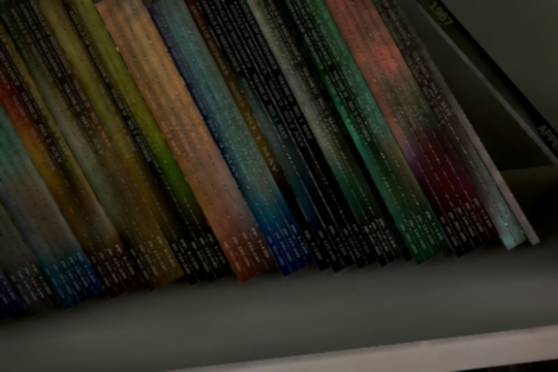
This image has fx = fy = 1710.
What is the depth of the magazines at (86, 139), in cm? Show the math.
Real size ≈ 2.8 cm
Opposite edges: (71, 148), (107, 129)
Size in pixels = √((107 − 71)² + (148 − 129)²) = 41 px
Distance = focal length × real size / size in pixels = 1710 × 2.8 / 41 = 116.8 cm
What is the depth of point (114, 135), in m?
1.181
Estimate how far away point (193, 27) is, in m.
1.163
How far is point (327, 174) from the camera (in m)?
1.213
